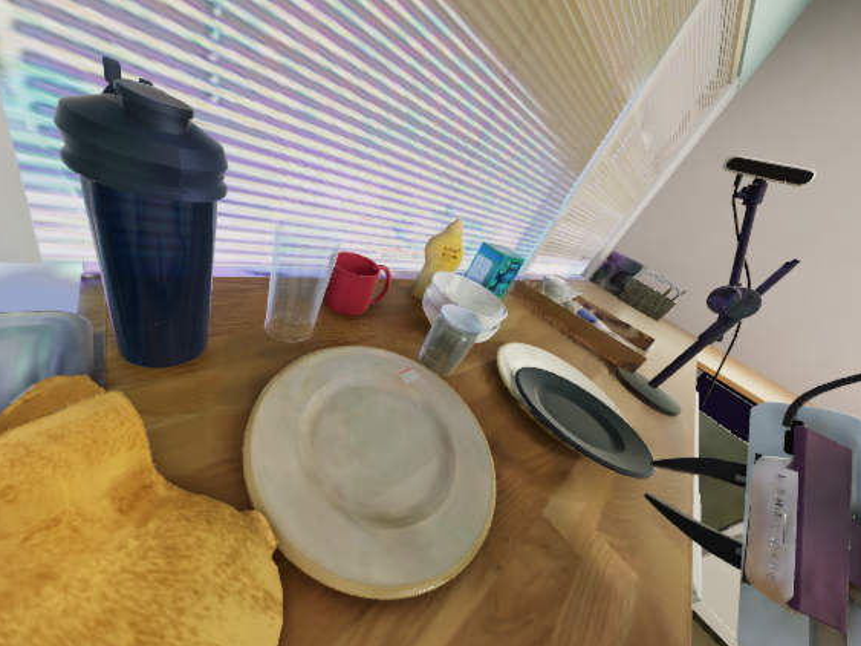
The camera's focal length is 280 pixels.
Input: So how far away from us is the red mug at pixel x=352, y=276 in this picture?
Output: 431 millimetres
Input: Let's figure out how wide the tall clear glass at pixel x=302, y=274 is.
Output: 63 millimetres
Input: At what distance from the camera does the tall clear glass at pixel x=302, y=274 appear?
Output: 321 millimetres
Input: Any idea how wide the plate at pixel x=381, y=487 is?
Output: 241 millimetres
